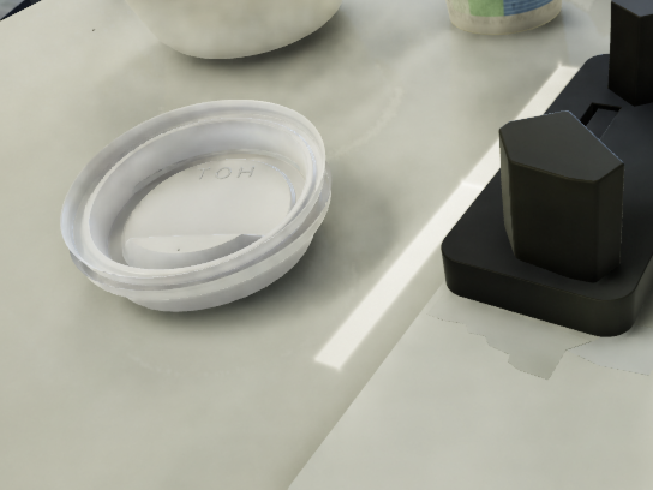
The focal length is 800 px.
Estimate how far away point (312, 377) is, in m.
0.233
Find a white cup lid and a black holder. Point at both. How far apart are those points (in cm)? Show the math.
White cup lid: pixel (161, 227), depth ~ 28.4 cm
Black holder: pixel (628, 136), depth ~ 27.3 cm
Difference in the image plane ~ 16.7 cm
Depth difference = 28.4 - 27.3 = 1.1 cm
Distance = sqrt(difference in the image plane**2 + depth difference**2) = sqrt(16.7**2 + 1.1**2) = 16.7 cm
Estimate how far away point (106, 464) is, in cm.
21.8
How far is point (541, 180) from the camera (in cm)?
20.5
